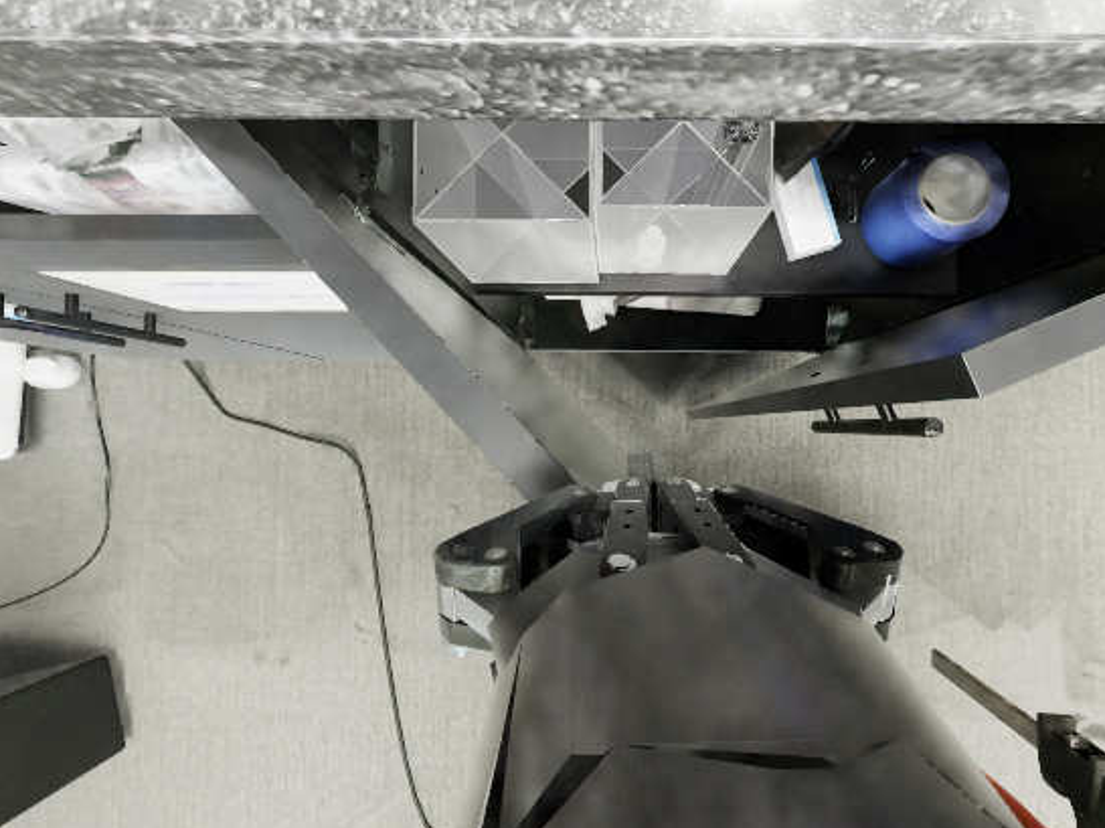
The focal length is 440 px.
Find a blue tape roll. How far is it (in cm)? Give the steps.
Location: (978, 181)
Endpoints: (909, 155), (958, 246)
Span in pixels = √((958 − 909)² + (246 − 155)²) = 103 px
Physical span ≈ 10.5 cm
Distance = focal length × physical span / span in pixels = 440 × 10.5 / 103 = 44.9 cm
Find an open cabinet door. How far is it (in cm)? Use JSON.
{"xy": [454, 375], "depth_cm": 17.2}
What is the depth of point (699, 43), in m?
0.137
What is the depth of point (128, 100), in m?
0.162
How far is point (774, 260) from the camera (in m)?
0.516
